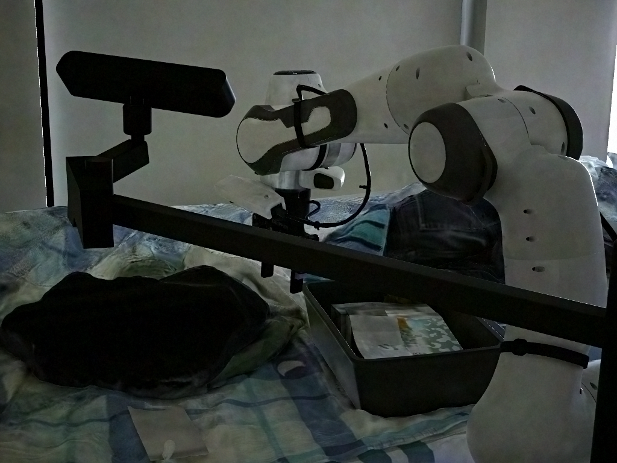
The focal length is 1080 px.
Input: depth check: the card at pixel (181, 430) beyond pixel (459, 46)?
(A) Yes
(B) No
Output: A
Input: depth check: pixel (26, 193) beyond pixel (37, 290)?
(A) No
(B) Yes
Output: B
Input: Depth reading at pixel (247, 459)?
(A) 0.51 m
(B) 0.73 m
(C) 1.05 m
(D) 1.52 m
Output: D
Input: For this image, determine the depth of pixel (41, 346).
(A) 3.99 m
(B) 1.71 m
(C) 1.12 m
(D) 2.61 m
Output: B
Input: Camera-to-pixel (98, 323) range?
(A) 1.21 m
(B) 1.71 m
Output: B
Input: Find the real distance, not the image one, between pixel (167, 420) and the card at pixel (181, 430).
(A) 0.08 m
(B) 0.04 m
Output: B
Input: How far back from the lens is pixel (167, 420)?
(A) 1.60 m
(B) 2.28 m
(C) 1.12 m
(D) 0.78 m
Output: A
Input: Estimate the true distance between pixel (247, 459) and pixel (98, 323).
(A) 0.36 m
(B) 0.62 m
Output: A
